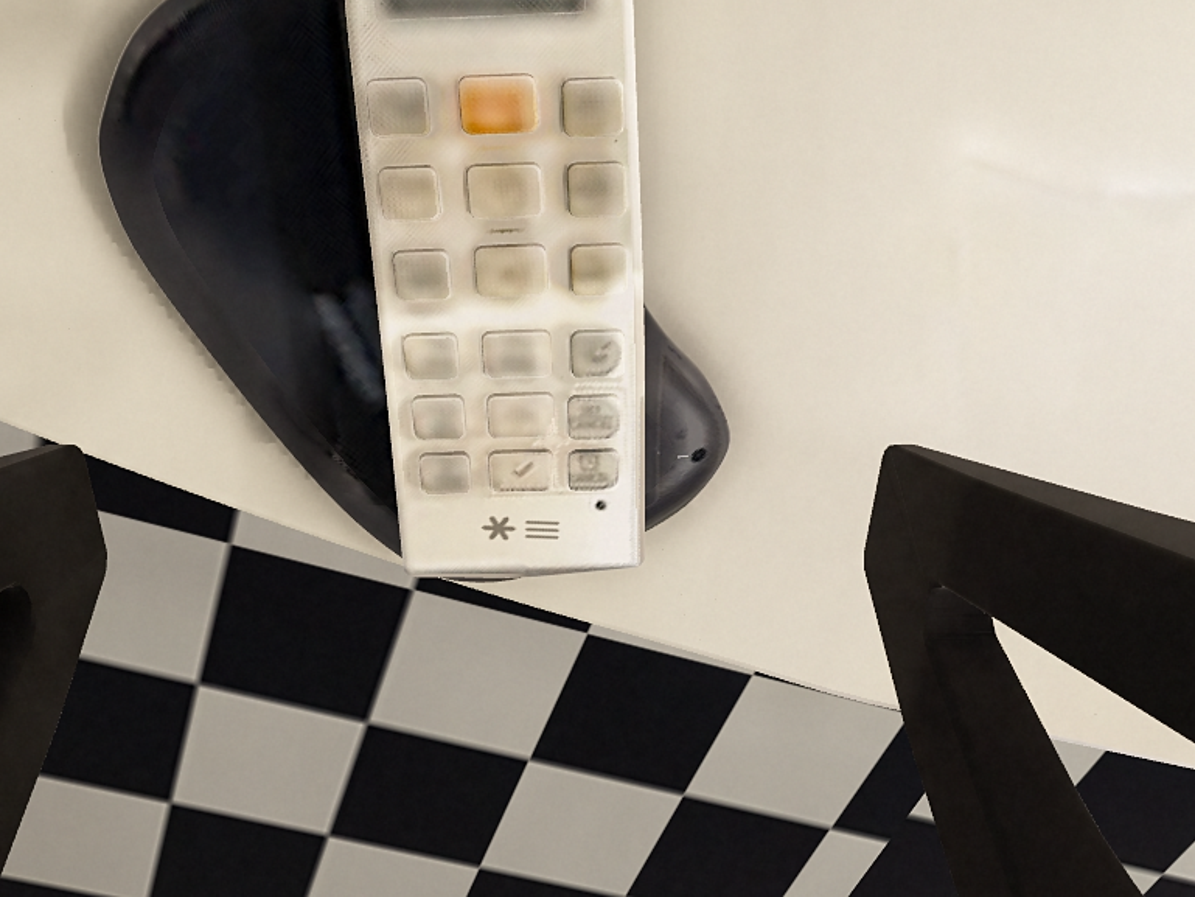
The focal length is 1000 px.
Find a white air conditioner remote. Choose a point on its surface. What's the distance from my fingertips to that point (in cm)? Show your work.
Where the fingertips would meet: pixel (484, 502), depth ≈ 9.8 cm
White air conditioner remote: pixel (488, 446), depth ≈ 17.7 cm
Forward = object depth - fingertip depth = 17.7 - 9.8 = 7.9 cm
Right of the fingertips ≈ -0.3 cm
Down from the fingertips ≈ -0.2 cm
Straight-line distance = √(forward² + right² + down²) = √(7.9² + (-0.3)² + (-0.2)²) = 7.9 cm
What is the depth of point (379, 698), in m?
1.254
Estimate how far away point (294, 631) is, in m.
1.202
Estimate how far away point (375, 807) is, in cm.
134.7
